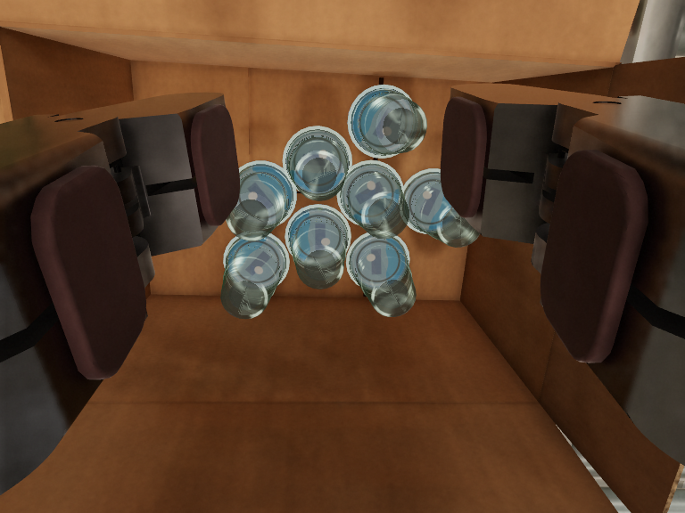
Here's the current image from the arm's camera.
Input: Depth of the spot at <547, 323> from the viewer?
Output: 29.7 centimetres or so.
Input: distance camera the clear water cup near <268, 263>
Output: Close to 38.0 centimetres.
Input: From the camera's point of view, is the spot at <565, 419> or the spot at <374, 497> farther away?
Output: The spot at <565, 419>, it's more distant.
Input: Does the gap between the lens and the spot at <438, 69> exceed 10 centimetres? Write 1 for yes and 0 for no.
Output: 1
Input: Which of the spot at <35, 450> and the spot at <626, 435> is at the greater distance from the camera?
Output: I'd go with the spot at <626, 435>.
Input: the depth at the spot at <209, 58>?
Output: Maybe 31.8 centimetres.
